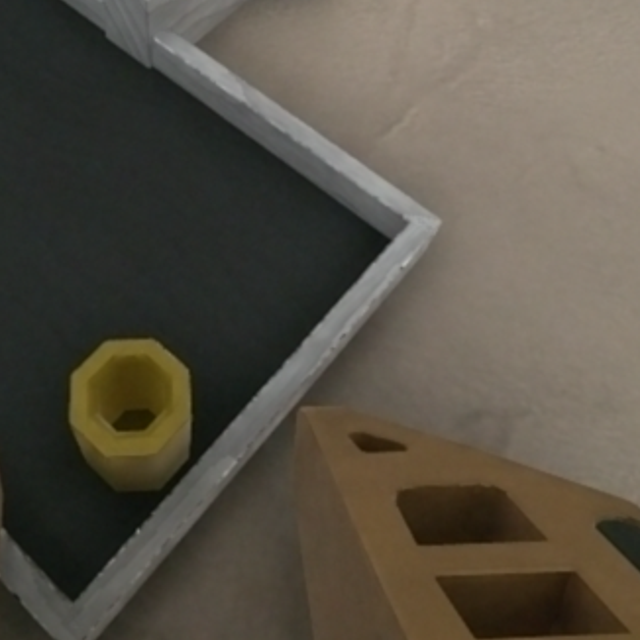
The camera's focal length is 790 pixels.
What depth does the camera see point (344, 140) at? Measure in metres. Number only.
0.151

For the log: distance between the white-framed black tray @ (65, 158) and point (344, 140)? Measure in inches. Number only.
2.1

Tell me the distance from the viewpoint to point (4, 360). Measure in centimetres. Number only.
11.9

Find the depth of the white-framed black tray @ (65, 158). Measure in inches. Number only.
5.3

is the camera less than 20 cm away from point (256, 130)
Yes.

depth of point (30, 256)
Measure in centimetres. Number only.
12.6

